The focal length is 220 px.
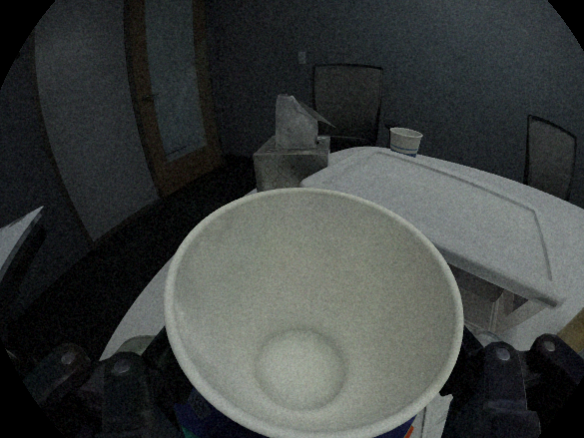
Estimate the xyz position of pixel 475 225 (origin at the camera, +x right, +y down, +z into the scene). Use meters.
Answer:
(0.196, 0.009, 0.183)

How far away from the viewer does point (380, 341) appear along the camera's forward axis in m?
0.089

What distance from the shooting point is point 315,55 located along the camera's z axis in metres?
1.485

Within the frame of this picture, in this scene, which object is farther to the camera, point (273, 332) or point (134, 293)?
point (134, 293)

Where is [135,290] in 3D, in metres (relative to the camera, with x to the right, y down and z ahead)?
(-0.975, 0.449, 1.112)

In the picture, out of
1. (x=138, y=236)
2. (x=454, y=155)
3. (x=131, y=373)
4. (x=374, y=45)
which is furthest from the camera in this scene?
(x=138, y=236)

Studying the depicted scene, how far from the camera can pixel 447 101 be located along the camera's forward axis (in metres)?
1.181

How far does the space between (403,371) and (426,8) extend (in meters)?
1.921

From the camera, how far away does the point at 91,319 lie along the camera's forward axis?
893 millimetres

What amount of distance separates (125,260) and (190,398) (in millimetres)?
1657

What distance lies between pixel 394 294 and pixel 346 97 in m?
1.536

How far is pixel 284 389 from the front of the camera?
0.371ft

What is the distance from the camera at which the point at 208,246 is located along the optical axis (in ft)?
0.249

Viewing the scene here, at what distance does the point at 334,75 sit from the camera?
1.298m

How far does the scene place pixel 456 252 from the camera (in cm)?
15.3

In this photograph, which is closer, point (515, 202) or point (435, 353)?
point (435, 353)

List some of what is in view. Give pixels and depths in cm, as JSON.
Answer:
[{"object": "paper cup", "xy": [331, 269], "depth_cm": 11.2}, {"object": "tissue", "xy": [291, 114], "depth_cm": 30.1}]

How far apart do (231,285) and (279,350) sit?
0.076m
